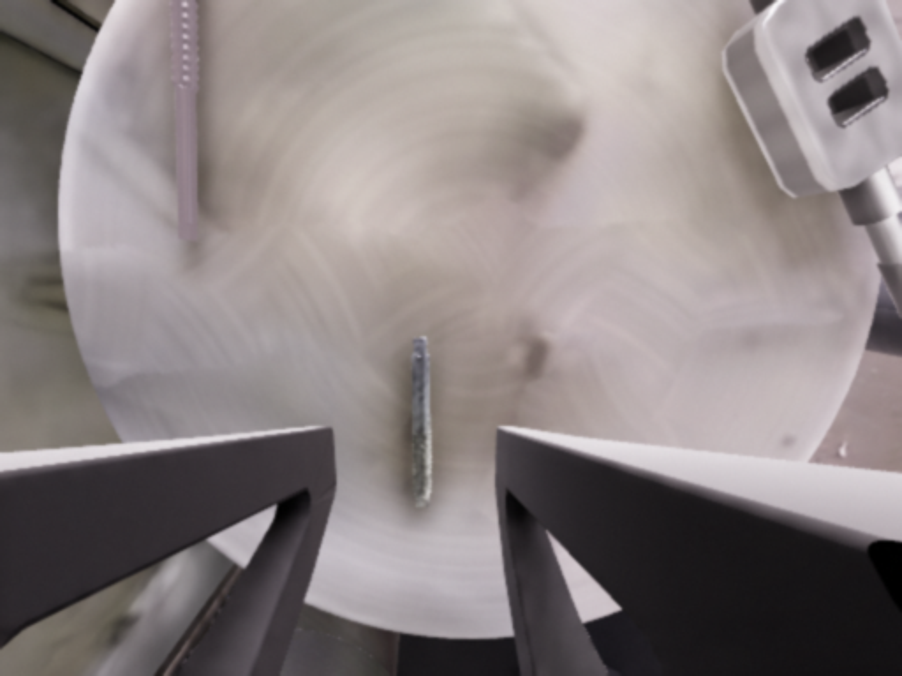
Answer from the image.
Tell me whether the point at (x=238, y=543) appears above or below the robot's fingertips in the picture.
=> below
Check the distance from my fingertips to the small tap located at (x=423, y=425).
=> ~3.1 centimeters
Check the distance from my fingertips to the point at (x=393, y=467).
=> ~4.4 centimeters
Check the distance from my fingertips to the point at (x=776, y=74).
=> ~11.7 centimeters
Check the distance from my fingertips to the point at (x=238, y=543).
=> ~8.5 centimeters
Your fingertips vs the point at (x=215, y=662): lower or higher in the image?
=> higher
